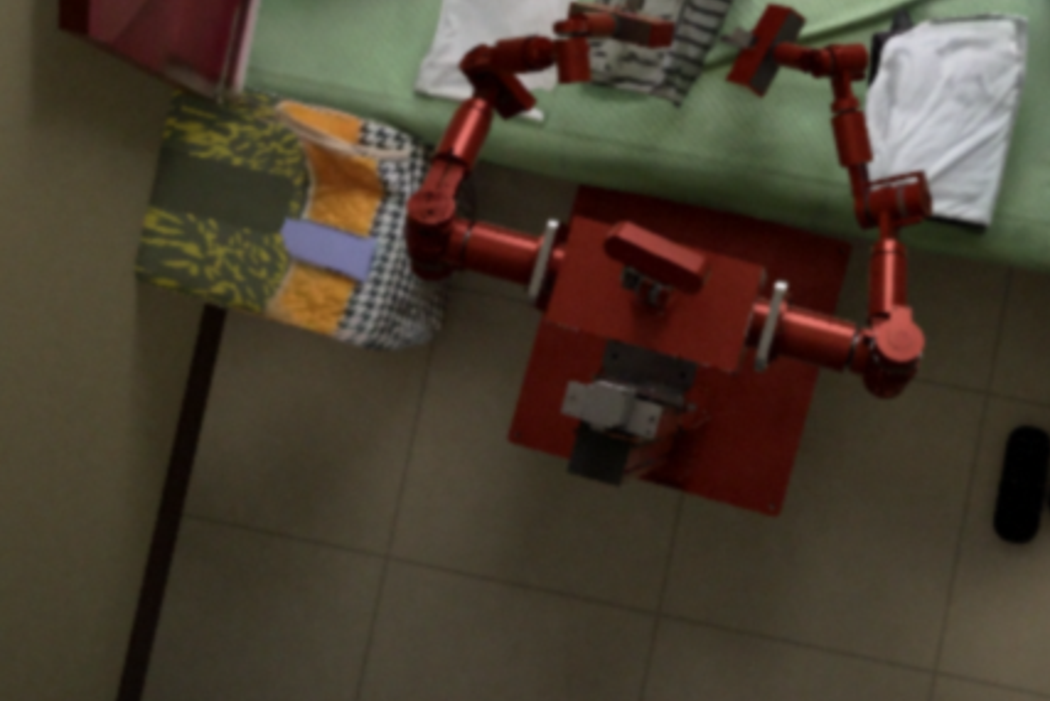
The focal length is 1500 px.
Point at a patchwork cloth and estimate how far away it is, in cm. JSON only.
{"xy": [274, 198], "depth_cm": 283.3}
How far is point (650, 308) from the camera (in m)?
2.288
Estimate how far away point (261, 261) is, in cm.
282.2
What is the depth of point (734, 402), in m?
2.978
